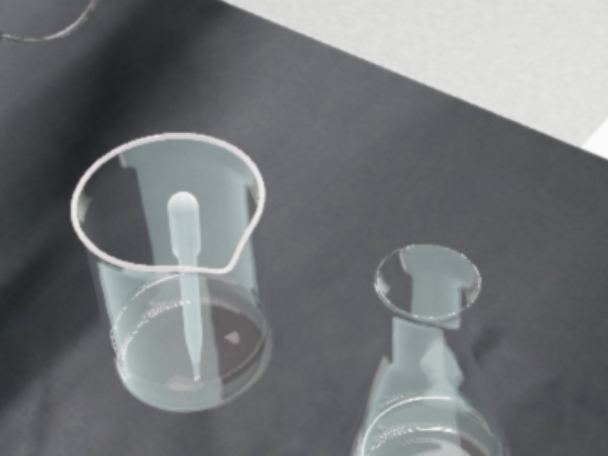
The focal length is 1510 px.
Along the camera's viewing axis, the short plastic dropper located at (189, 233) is sixty-seven centimetres out.
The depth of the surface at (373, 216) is eighty-eight centimetres.
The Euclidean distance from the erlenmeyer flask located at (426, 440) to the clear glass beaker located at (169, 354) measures fourteen centimetres.
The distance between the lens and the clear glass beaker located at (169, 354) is seventy-five centimetres.
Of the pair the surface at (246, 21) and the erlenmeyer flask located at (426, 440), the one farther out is the surface at (246, 21).
